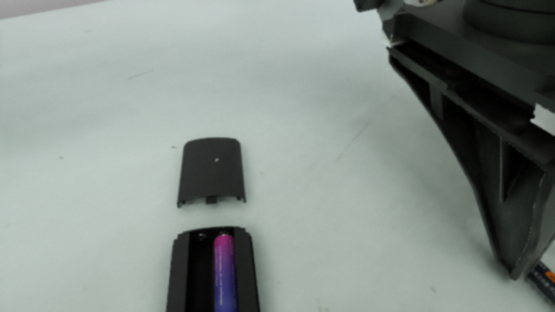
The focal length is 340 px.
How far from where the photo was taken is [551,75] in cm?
10.1

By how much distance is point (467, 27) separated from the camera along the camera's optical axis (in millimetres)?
132

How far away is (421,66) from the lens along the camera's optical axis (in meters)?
0.154

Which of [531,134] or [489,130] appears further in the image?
[489,130]

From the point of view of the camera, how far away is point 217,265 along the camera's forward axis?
15.4cm

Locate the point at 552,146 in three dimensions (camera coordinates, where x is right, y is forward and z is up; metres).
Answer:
(0.089, 0.111, 0.003)

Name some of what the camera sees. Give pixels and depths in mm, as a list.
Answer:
- black remote control (188, 250): 159 mm

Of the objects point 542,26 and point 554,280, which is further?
point 554,280

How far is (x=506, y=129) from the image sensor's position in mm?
121

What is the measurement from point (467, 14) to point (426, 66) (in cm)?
2.6

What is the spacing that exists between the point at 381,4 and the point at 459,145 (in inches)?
4.12

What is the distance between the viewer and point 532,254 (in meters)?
0.142

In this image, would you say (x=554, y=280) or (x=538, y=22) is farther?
(x=554, y=280)

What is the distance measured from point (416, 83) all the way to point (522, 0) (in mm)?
62

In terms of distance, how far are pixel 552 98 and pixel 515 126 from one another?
2.1 cm

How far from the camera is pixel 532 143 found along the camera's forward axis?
0.114 meters

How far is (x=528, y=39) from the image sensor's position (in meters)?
0.116

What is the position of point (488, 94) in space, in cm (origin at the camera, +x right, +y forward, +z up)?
(8.4, 13.7, 2.4)
